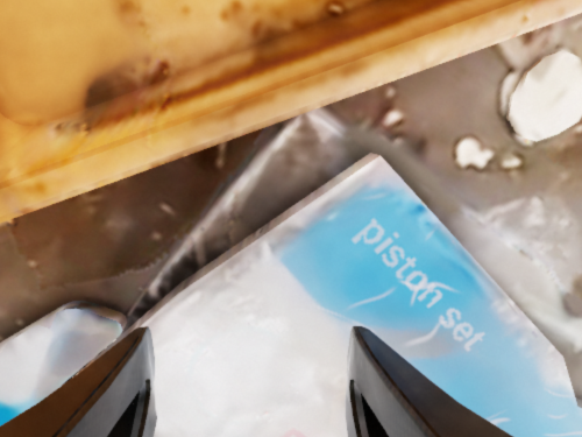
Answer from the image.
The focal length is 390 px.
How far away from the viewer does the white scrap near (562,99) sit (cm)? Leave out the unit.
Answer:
18
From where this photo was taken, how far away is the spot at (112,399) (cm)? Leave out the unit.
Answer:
7
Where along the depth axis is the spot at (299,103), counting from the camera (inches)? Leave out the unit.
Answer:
5
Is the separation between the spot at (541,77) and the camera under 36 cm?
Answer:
yes
